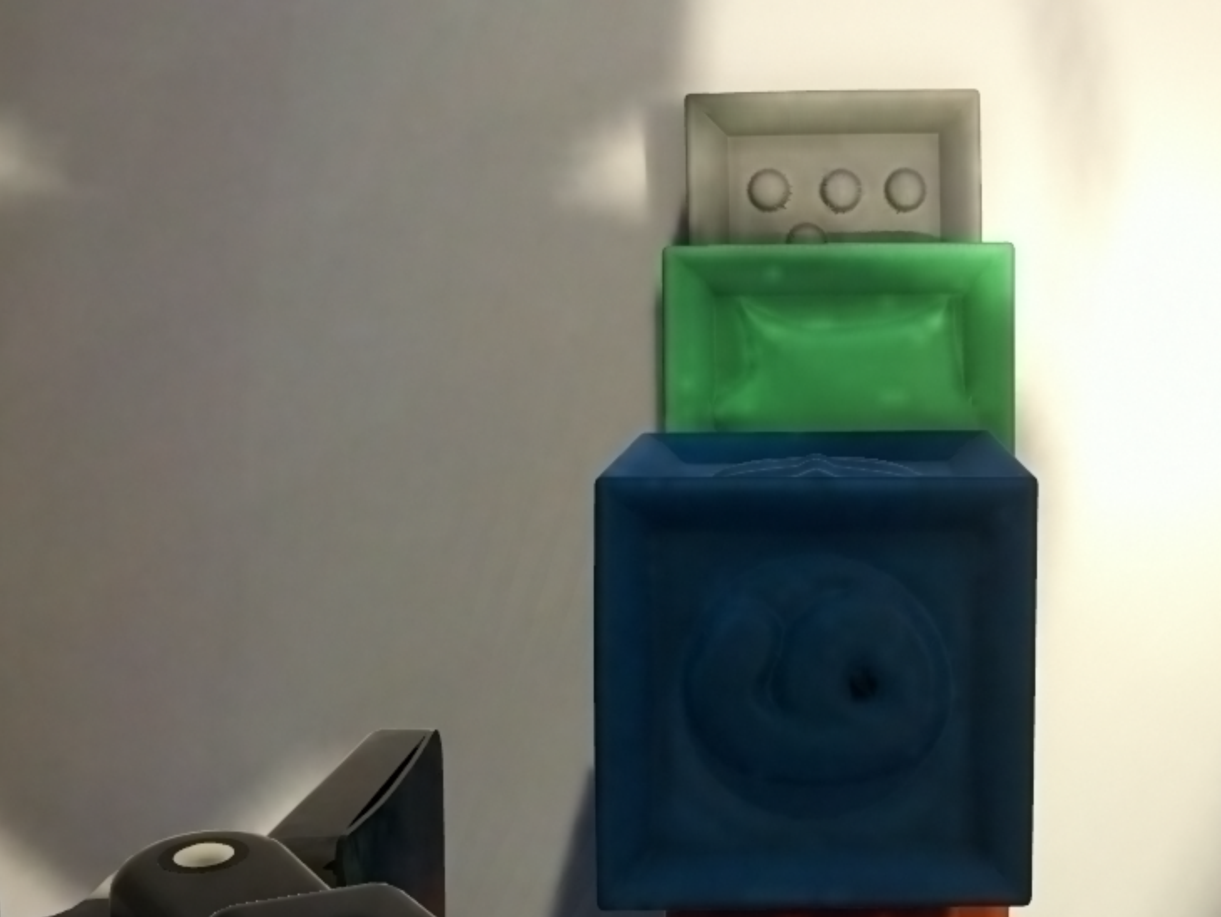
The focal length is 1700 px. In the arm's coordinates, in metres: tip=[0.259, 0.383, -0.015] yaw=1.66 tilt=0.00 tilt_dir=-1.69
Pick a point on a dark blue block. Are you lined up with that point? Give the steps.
Dark blue block: at (805, 703)
Spot straight below the gripper: (831, 703)
Offset right in the picture: about -0.003 m
Offset up in the picture: about -0.001 m
Picture right, in the arm's axes = (cos(yaw), sin(yaw)) = (cos(1.66), sin(1.66)) = (-0.089, 0.996)
Picture up, in the arm's axes = (-sin(yaw), cos(yaw)) = (-0.996, -0.089)
Move = offset right * picture right + offset up * picture up = -0.003 * (-0.089, 0.996) + (-0.001) * (-0.996, -0.089) = (0.001, -0.003) m
New position = tip + move = (0.259, 0.383) + (0.001, -0.003) = (0.260, 0.380) m
Distance to move = sqrt(0.001^2 + (-0.003)^2) = 0.003 m
Lined up (within 0.02 m)? 0.003 < 0.02, so yes
